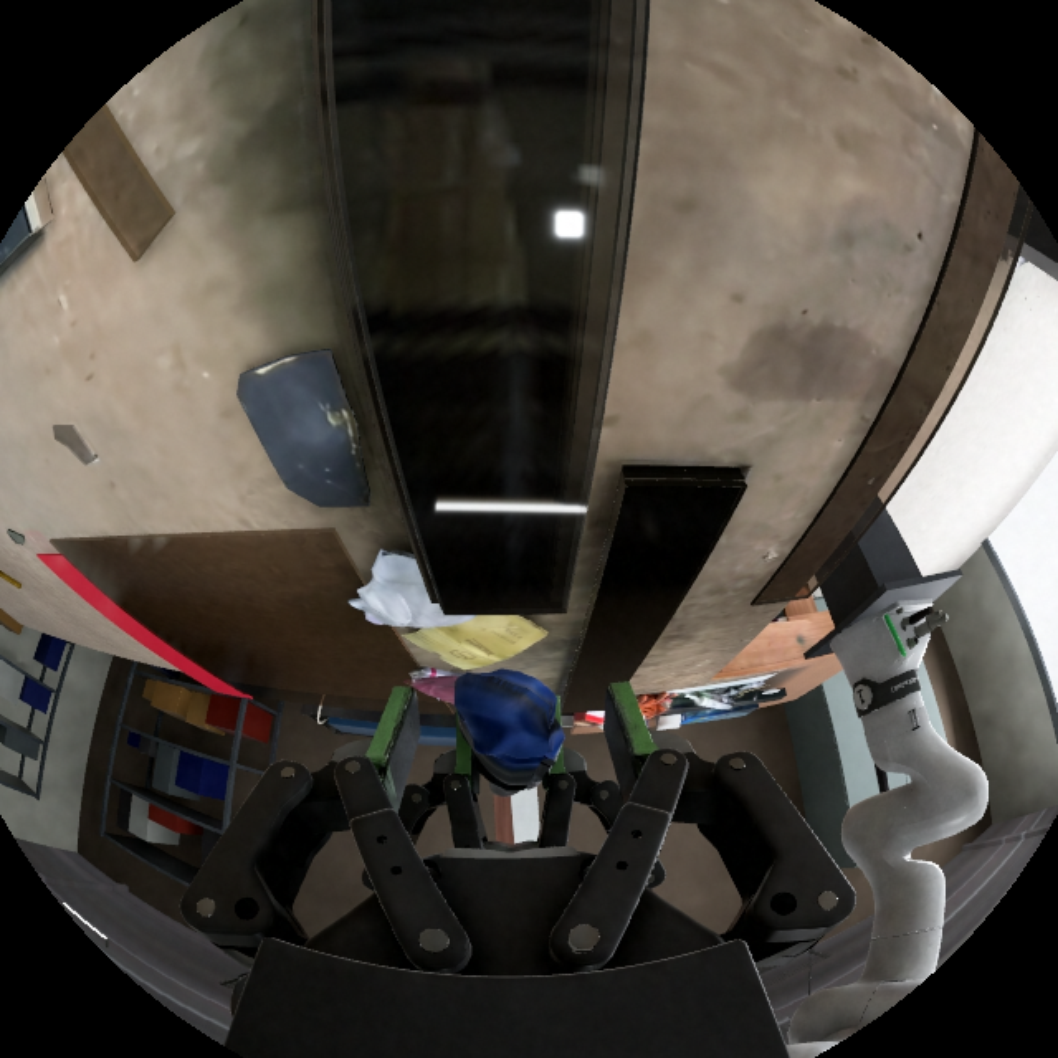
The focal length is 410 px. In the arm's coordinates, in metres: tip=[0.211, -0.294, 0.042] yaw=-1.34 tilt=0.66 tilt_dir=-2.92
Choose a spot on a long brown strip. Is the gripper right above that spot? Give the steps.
Long brown strip: at (936, 390)
Going straight down, the gripper lands at: (510, 678)
Gap right in the picture ≈ 0.317 m
Gap up in the picture ≈ 0.073 m
Picture right, in the arm's axes = (cos(yaw), sin(yaw)) = (cos(-1.34), sin(-1.34)) = (0.229, -0.973)
Picture up, in the arm's axes = (-sin(yaw), cos(yaw)) = (0.973, 0.229)
Move = gap right × picture right + gap up × picture up = 0.317 × (0.229, -0.973) + 0.073 × (0.973, 0.229) = (0.144, -0.292) m
Target = tip + move = (0.211, -0.294) + (0.144, -0.292) = (0.355, -0.586) m
Distance to move = √(0.144² + (-0.292)²) = 0.326 m
Lined up (within 0.02 m)? 0.326 ≥ 0.02, so no
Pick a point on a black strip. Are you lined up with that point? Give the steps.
Black strip: at (625, 615)
Going straight down, the gripper lands at: (510, 678)
Gap right in the picture ≈ 0.106 m
Gap up in the picture ≈ -0.201 m (as if seen from straight overhead; perspective puts the point's pixel above the landing spot)
Picture right, in the arm's axes = (cos(yaw), sin(yaw)) = (cos(-1.34), sin(-1.34)) = (0.229, -0.973)
Picture up, in the arm's axes = (-sin(yaw), cos(yaw)) = (0.973, 0.229)
Move = gap right × picture right + gap up × picture up = 0.106 × (0.229, -0.973) + (-0.201) × (0.973, 0.229) = (-0.171, -0.149) m
Target = tip + move = (0.211, -0.294) + (-0.171, -0.149) = (0.040, -0.443) m
Distance to move = √((-0.171)² + (-0.149)²) = 0.227 m
Lined up (within 0.02 m)? 0.227 ≥ 0.02, so no
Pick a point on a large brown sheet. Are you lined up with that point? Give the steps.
Large brown sheet: at (286, 599)
Going straight down, the gripper lands at: (510, 678)
Gap right in the picture ≈ -0.244 m
Gap up in the picture ≈ -0.191 m (as if seen from straight overhead; perspective puts the point's pixel above the landing spot)
Picture right, in the arm's axes = (cos(yaw), sin(yaw)) = (cos(-1.34), sin(-1.34)) = (0.229, -0.973)
Picture up, in the arm's axes = (-sin(yaw), cos(yaw)) = (0.973, 0.229)
Move = gap right × picture right + gap up × picture up = -0.244 × (0.229, -0.973) + (-0.191) × (0.973, 0.229) = (-0.242, 0.194) m
Target = tip + move = (0.211, -0.294) + (-0.242, 0.194) = (-0.031, -0.100) m
Distance to move = √((-0.242)² + 0.194²) = 0.310 m
Lined up (within 0.02 m)? 0.310 ≥ 0.02, so no
